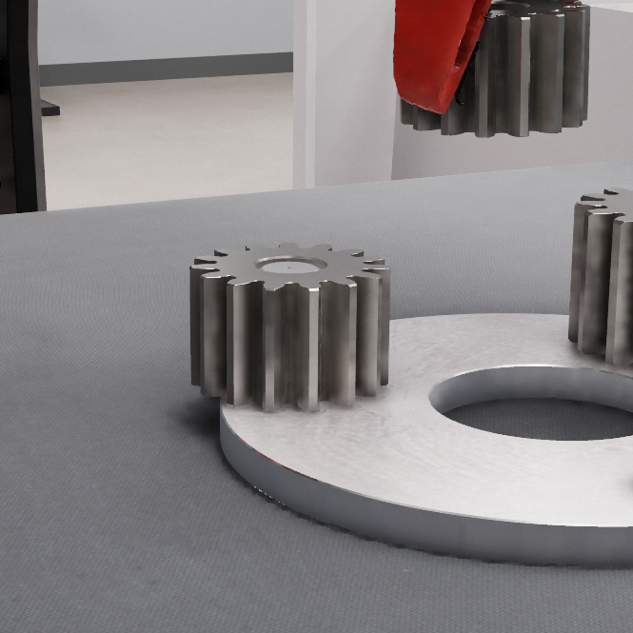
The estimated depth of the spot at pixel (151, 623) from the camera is 0.281m.
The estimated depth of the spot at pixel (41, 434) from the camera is 0.368m.
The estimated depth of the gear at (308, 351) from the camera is 0.355m.
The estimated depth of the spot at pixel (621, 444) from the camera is 0.342m.
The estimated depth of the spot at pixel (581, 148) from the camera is 2.189m.
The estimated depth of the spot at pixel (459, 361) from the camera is 0.395m.
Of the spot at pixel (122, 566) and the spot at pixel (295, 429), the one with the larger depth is the spot at pixel (295, 429).
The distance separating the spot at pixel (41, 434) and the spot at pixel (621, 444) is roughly 0.119m.
